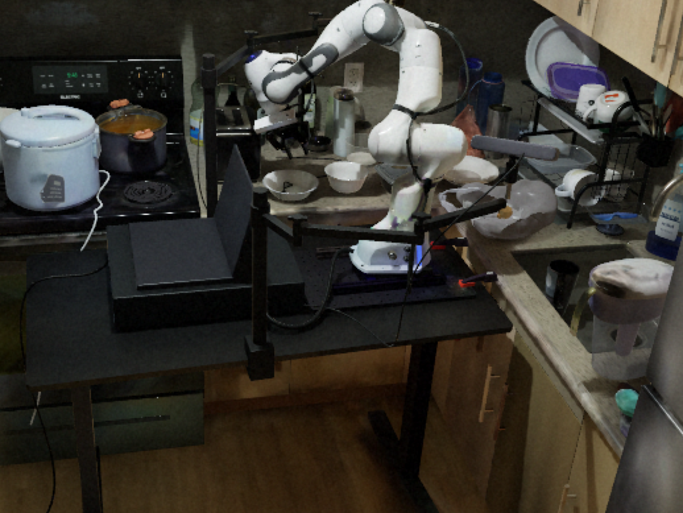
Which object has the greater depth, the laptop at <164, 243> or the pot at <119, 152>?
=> The pot
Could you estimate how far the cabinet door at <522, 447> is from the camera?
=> 2.56 m
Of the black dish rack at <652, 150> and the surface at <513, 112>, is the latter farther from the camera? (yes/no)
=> Yes
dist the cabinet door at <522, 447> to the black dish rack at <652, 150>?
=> 0.95 m
